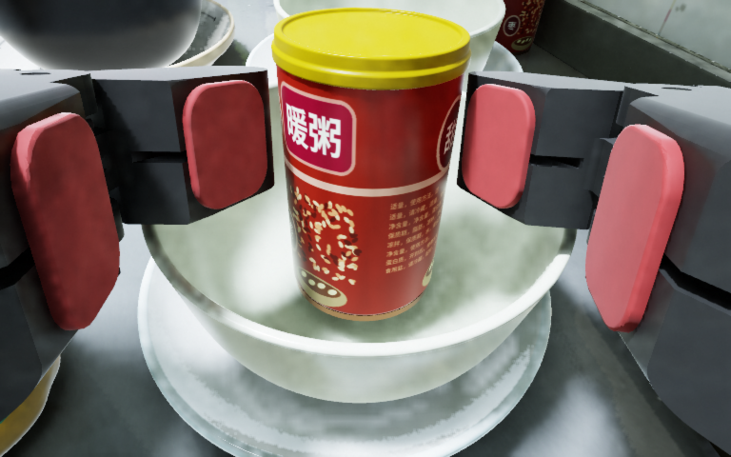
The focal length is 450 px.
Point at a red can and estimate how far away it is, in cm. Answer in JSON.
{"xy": [400, 165], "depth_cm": 13.5}
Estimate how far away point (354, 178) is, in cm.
13.6
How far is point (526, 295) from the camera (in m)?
0.123
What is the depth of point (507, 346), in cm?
18.1
